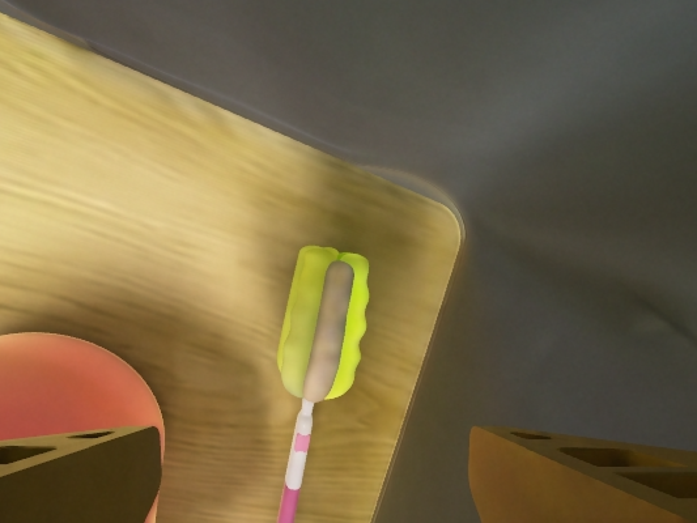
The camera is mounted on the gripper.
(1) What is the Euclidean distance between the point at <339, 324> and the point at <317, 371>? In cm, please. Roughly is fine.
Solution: 3
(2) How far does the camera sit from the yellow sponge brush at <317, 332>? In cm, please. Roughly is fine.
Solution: 23
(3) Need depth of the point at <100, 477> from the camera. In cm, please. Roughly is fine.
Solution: 6
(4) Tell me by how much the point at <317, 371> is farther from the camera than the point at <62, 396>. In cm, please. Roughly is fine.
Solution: 7
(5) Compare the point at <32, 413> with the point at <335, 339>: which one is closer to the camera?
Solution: point at <32, 413>
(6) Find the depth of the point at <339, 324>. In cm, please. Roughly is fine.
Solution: 22
